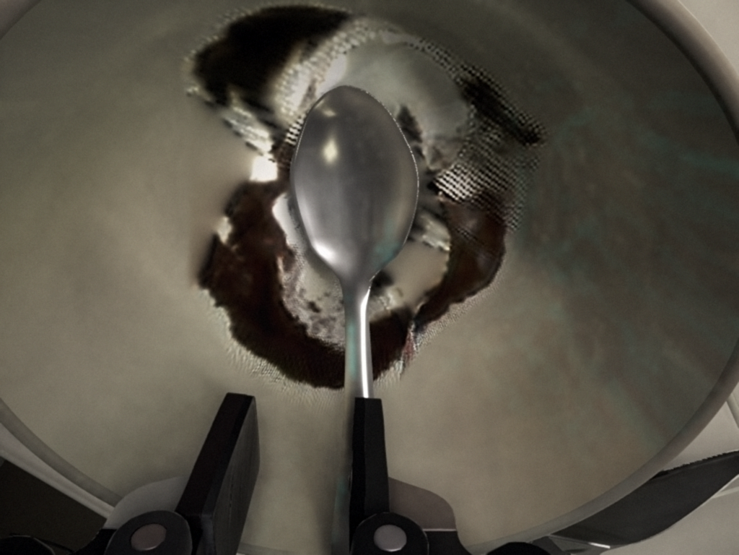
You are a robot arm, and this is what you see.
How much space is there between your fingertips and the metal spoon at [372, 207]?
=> 57 mm.
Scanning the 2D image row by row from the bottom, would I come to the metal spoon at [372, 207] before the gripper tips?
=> No.
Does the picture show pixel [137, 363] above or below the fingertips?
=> Above.
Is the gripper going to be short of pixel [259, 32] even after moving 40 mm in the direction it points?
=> No.
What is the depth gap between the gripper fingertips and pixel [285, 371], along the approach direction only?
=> 37 mm.
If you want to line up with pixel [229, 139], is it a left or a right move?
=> Left.
